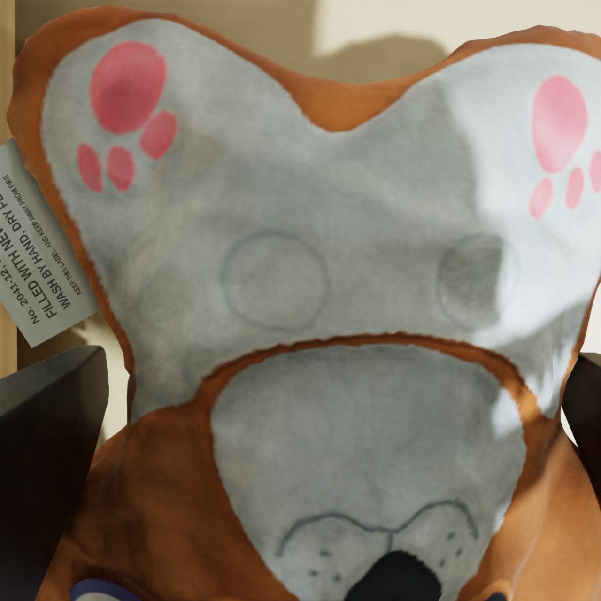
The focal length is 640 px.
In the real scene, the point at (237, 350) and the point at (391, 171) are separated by 3 cm, point to point.
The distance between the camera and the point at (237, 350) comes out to 8 cm.
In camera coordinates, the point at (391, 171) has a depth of 8 cm.
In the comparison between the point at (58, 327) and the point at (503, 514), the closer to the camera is the point at (503, 514).
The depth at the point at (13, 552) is 8 cm.
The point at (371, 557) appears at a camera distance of 8 cm.
